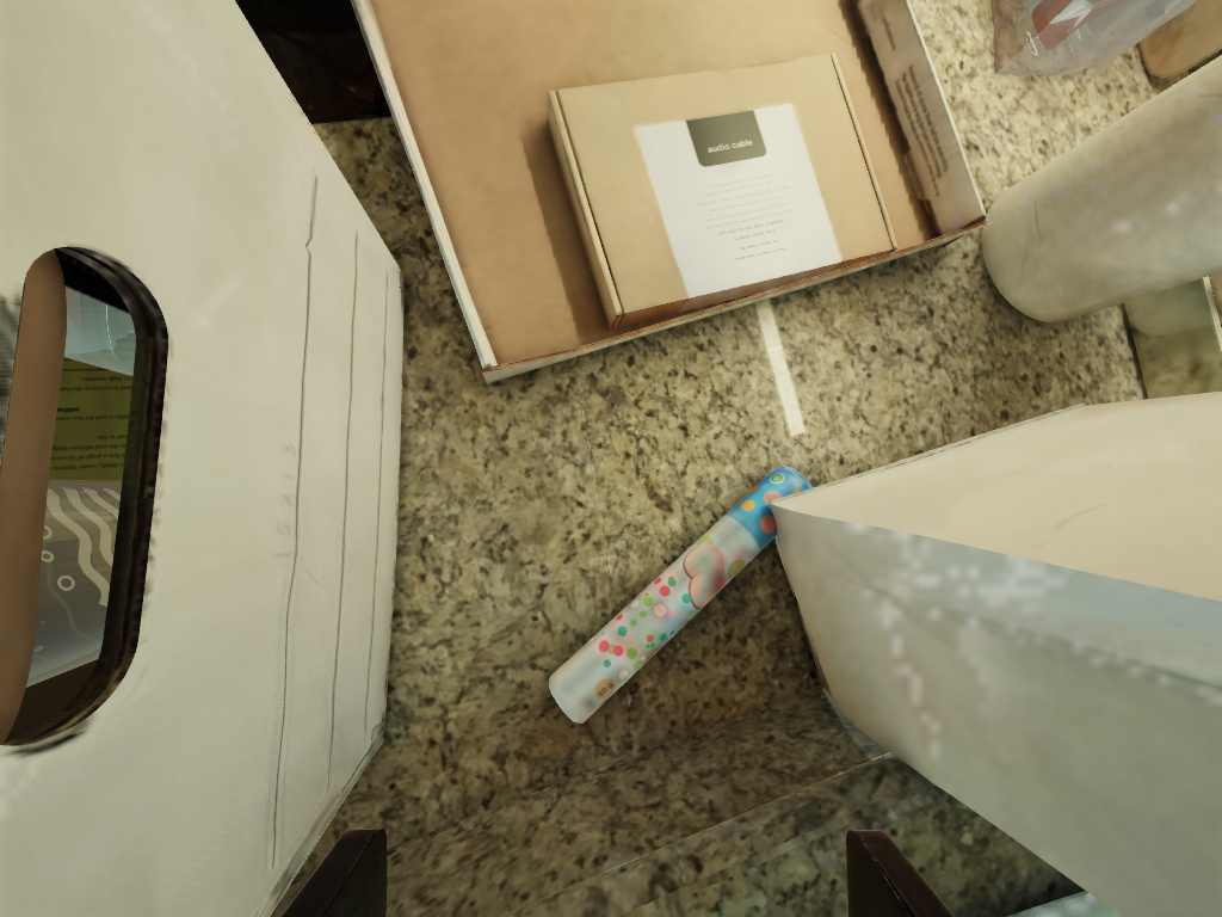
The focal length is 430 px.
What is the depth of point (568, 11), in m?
0.328
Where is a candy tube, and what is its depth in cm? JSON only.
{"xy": [735, 536], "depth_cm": 29.1}
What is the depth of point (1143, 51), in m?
0.430
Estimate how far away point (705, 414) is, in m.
0.327
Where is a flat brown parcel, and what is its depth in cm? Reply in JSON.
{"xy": [711, 225], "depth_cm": 30.8}
